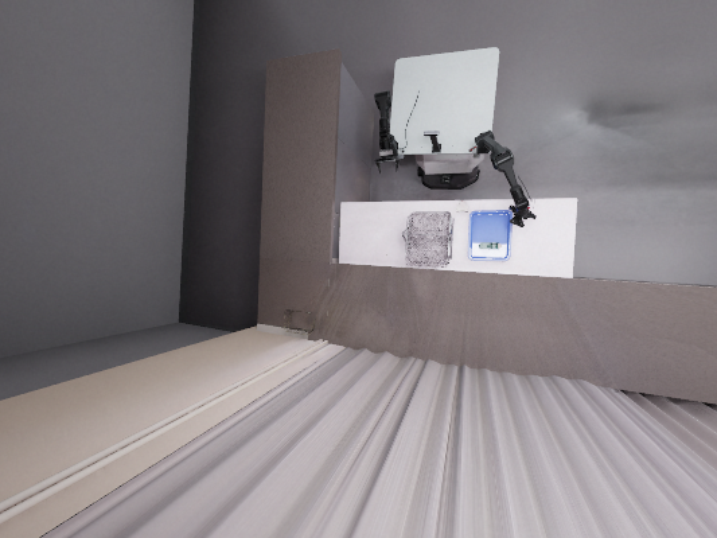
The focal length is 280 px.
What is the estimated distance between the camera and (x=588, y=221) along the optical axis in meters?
2.143

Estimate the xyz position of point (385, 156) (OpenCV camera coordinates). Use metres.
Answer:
(0.175, -0.705, 1.773)

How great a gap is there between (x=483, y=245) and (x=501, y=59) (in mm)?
1853

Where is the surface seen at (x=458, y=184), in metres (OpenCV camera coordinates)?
(0.881, -0.739, 2.419)

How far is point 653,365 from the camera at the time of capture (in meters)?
1.373

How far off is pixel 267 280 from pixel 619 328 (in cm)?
231.5

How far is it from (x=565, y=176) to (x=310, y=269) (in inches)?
87.16

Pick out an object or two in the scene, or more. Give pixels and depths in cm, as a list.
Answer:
- blue tray (498,222): 173.1 cm
- grey mesh rack (406,257): 178.7 cm

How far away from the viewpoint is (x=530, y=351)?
159.6 centimetres

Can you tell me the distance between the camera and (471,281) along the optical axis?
171.3 centimetres

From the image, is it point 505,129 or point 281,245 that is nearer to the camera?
point 281,245

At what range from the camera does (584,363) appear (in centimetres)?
149.3

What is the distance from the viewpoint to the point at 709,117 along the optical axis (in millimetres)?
1844

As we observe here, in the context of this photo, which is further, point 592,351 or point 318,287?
point 318,287

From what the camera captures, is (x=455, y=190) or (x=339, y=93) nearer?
(x=339, y=93)

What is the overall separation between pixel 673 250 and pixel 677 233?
0.135m

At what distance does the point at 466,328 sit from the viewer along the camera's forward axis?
173.3 cm

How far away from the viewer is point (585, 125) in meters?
2.140
